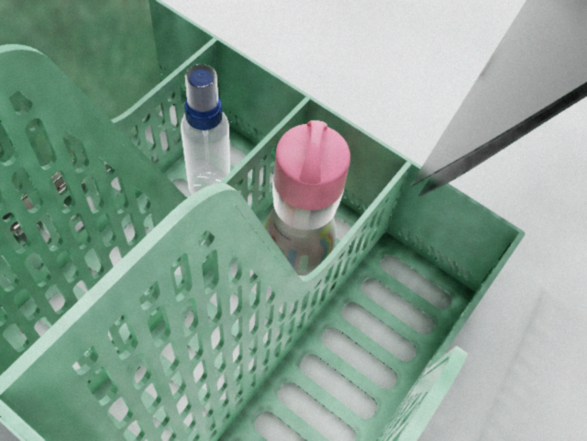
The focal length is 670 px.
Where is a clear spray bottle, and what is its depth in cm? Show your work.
Location: (200, 170)
Endpoints: (183, 146), (229, 144)
Size in the image = √((229 − 183)² + (146 − 144)²) = 46 px
Real size ≈ 3.0 cm
Distance = focal length × real size ÷ size in the image = 670 × 3.0 ÷ 46 = 43.7 cm
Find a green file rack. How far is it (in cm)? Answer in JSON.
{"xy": [146, 261], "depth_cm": 17.3}
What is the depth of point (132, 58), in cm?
46.0
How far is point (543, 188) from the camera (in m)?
0.53
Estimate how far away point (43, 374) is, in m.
0.16
